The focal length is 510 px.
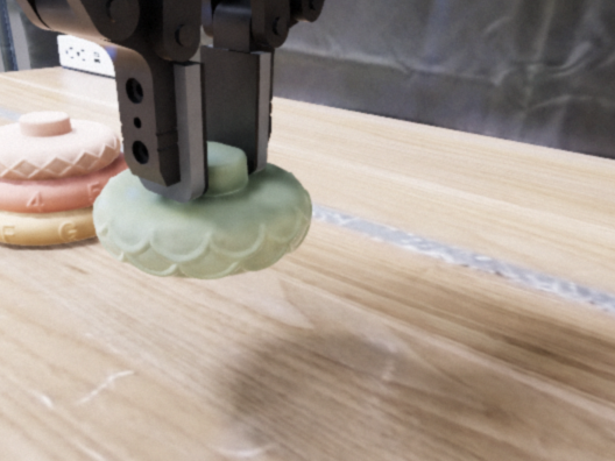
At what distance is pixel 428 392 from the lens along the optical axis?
18.4cm

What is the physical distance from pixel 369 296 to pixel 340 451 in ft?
0.295

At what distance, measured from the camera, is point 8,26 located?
2.607 feet

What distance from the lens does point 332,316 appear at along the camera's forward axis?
0.731 feet

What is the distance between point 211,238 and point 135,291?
11.7 cm

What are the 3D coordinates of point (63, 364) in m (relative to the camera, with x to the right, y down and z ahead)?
(-0.090, 0.049, 0.185)

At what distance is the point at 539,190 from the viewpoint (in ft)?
1.242

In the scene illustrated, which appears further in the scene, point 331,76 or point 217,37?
point 331,76

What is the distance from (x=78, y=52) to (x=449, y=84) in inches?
21.09

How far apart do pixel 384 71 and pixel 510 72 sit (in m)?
0.128

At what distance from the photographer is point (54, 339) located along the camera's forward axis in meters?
0.198

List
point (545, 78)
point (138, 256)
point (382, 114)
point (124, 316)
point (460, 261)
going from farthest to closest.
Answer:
point (382, 114) > point (545, 78) > point (460, 261) > point (124, 316) > point (138, 256)

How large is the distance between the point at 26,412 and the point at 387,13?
49.0 cm

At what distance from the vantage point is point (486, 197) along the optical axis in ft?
1.183

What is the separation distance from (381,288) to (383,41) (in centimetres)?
37.4

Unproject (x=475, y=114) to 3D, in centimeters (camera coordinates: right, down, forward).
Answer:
(16.6, -11.5, 51.3)

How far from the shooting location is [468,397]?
0.184m

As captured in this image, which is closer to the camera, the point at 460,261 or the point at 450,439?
the point at 450,439

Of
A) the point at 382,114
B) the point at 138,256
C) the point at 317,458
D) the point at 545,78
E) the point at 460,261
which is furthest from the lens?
the point at 382,114

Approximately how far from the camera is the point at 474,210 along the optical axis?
1.111 ft

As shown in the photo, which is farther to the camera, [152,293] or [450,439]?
[152,293]

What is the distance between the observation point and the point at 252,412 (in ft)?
0.560

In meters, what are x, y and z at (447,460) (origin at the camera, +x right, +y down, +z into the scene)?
(0.042, 0.070, 0.159)
